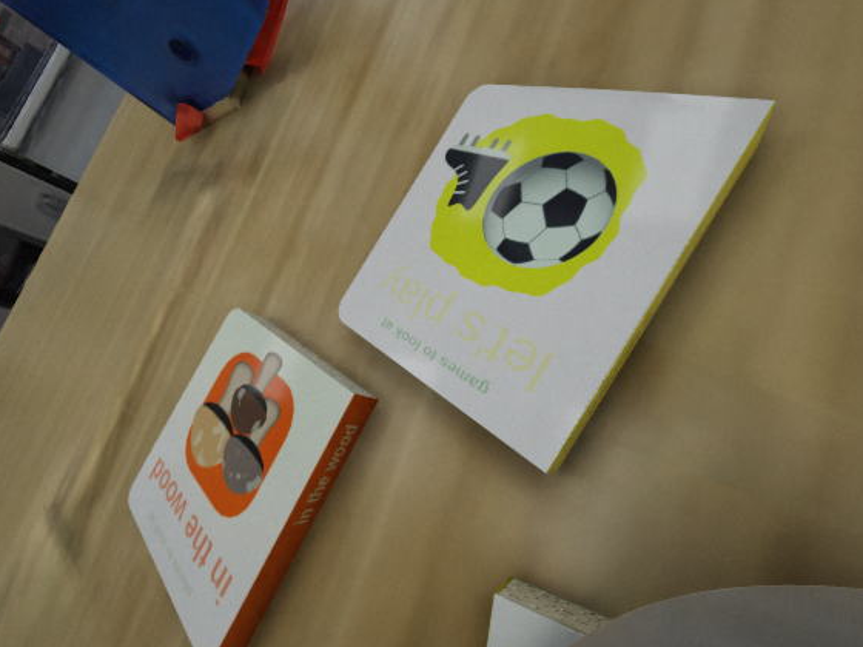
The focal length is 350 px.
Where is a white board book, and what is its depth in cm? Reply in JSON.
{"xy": [214, 533], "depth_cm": 12.5}
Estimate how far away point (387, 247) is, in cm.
12.5
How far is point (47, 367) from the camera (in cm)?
29.3
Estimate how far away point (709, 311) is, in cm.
8.6
